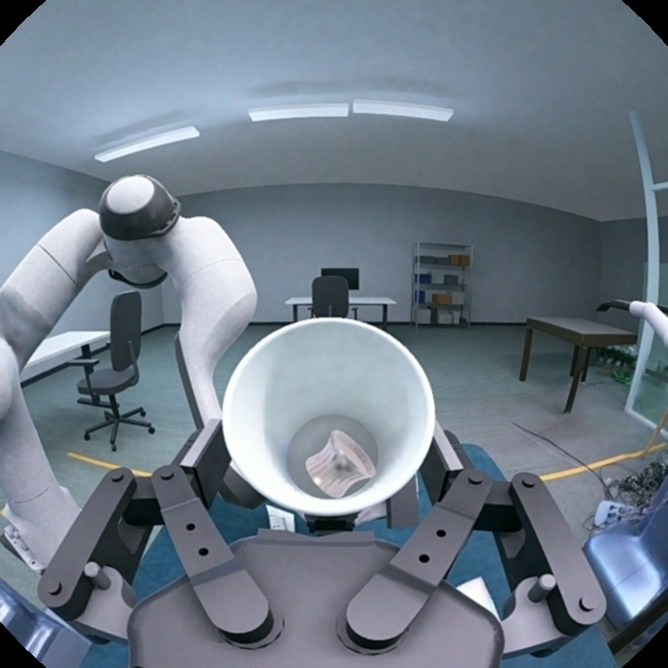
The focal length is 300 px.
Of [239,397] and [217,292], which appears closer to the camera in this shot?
[239,397]

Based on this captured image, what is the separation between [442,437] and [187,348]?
1.108ft

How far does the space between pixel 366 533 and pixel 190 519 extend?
0.152ft

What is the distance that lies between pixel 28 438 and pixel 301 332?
0.473 m

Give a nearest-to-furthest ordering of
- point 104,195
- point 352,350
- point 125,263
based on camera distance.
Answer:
1. point 352,350
2. point 104,195
3. point 125,263

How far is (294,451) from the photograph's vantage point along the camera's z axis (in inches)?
6.50

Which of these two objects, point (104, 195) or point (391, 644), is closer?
point (391, 644)

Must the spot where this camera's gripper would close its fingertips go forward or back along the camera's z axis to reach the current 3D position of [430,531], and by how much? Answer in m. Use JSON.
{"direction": "back", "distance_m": 0.074}

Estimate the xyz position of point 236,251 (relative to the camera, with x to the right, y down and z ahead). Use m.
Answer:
(-0.141, -0.118, 0.411)

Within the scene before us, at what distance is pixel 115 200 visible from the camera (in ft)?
0.945

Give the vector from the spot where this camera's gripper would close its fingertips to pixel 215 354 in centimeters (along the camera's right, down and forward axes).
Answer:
(-15.1, -1.8, 24.2)

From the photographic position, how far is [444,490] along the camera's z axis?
93 millimetres

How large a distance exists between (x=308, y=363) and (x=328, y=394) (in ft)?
0.105

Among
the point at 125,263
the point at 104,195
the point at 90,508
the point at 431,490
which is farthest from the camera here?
the point at 125,263

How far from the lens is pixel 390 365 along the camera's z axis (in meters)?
0.123

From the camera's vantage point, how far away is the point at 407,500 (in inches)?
9.43

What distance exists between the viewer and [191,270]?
36.6cm

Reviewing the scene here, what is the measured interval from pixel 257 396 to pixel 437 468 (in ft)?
0.252

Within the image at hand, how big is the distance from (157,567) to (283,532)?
20.18 inches

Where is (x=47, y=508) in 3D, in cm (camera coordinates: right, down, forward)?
(-44.6, 27.2, 26.3)

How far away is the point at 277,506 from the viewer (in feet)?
1.749

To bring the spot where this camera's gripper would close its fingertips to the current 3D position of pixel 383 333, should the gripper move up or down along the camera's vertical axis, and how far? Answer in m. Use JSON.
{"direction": "up", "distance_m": 0.045}

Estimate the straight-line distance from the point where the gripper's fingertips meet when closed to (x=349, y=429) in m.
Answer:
0.043

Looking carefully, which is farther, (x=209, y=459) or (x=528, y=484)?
(x=209, y=459)

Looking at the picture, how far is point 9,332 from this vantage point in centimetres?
26.4

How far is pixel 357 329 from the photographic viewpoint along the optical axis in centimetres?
12.1

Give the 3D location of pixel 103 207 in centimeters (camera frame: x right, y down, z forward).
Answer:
(-29.4, -16.2, 28.7)
